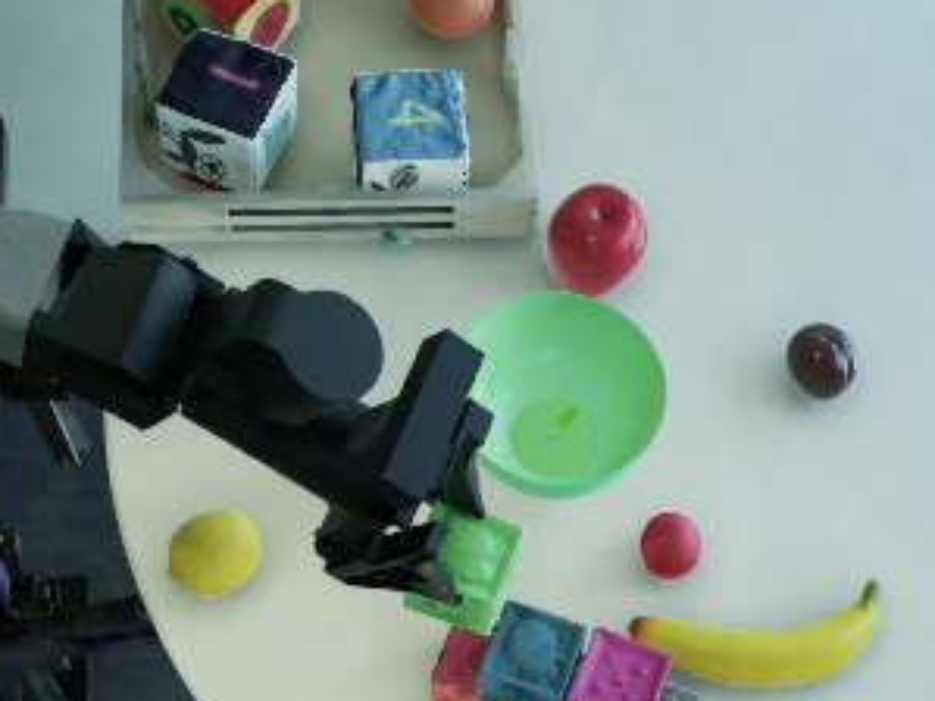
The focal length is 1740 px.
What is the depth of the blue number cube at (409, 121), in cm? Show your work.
Physical span ≈ 9.1 cm
Edges: (409, 68), (409, 190)
Span in pixels = 190 - 68 = 122 px
Distance = focal length × physical span / span in pixels = 1740 × 9.1 / 122 = 129.8 cm
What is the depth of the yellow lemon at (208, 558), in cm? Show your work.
Physical span ≈ 6.2 cm
Edges: (187, 591), (239, 513)
Span in pixels = √((239 - 187)² + (591 - 513)²) = 94 px
Distance = focal length × physical span / span in pixels = 1740 × 6.2 / 94 = 114.8 cm
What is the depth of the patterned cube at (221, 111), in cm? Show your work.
Physical span ≈ 11.7 cm
Edges: (183, 178), (260, 47)
Span in pixels = √((260 - 183)² + (178 - 47)²) = 152 px
Distance = focal length × physical span / span in pixels = 1740 × 11.7 / 152 = 133.9 cm
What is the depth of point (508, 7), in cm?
139.8
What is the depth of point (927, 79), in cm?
147.6
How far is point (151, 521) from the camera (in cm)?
121.5
